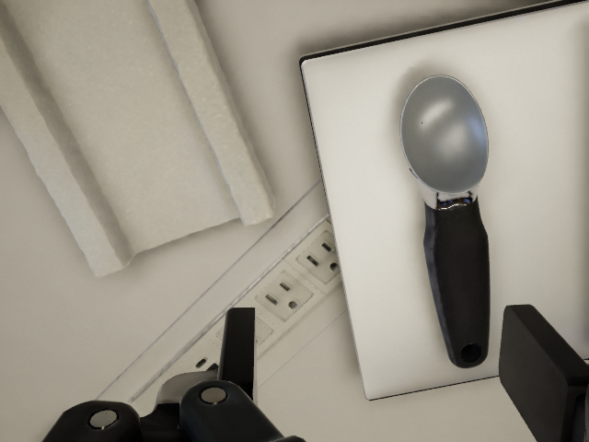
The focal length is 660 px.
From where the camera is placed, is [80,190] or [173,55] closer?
[173,55]

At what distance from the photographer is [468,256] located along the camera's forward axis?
36.7cm

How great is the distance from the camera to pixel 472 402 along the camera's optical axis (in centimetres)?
47.2

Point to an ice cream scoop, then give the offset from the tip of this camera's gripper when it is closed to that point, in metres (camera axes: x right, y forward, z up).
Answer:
(440, 101), offset (0.057, 0.181, 0.091)

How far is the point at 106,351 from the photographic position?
0.443 meters

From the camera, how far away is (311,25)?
1.187 ft

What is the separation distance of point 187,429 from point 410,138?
26.6 centimetres

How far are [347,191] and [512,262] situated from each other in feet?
0.366

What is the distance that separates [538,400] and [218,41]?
0.904ft

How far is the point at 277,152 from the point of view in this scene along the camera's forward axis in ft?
1.282

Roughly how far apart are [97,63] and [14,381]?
0.232m

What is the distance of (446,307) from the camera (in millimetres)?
384

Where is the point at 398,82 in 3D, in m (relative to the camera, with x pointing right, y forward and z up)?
(0.056, 0.354, 0.074)

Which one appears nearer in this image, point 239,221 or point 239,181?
point 239,181

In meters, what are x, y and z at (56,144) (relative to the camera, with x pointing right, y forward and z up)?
(-0.128, 0.356, 0.041)

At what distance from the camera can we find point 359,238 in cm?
38.9

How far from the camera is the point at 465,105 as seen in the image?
1.148ft

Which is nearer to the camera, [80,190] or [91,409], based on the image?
[91,409]
